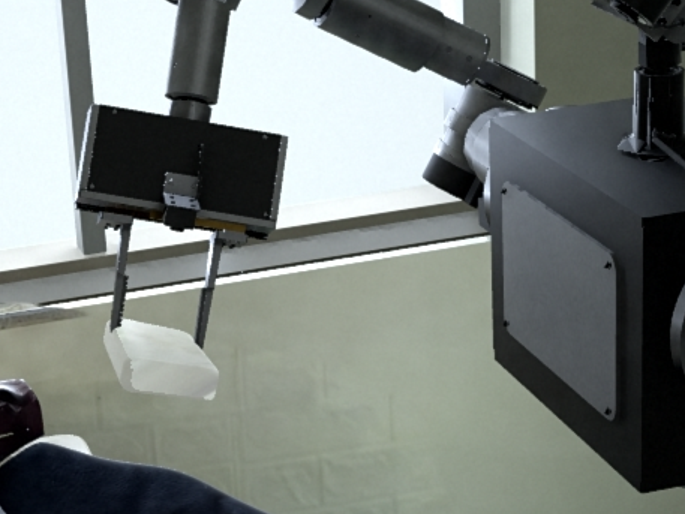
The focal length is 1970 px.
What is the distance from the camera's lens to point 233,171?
157.3 cm

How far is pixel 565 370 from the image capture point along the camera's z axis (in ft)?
5.428

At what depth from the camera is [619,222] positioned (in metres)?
1.522

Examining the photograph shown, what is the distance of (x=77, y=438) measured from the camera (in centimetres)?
235.7

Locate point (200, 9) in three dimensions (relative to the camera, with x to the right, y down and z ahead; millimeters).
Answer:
(-114, -199, 1583)

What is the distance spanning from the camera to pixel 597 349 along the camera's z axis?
1.588 metres

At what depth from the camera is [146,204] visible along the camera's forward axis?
1555mm

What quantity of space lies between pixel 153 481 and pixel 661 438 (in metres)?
0.480

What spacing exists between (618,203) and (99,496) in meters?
0.544

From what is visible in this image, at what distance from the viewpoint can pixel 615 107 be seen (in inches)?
69.02

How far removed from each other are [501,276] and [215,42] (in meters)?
0.358

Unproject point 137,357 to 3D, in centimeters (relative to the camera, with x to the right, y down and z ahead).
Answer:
(-15.5, 7.6, 148.5)

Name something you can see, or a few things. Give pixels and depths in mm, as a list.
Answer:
- maroon pouch [14,402]: 1728 mm

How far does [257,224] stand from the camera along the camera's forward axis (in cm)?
157.2
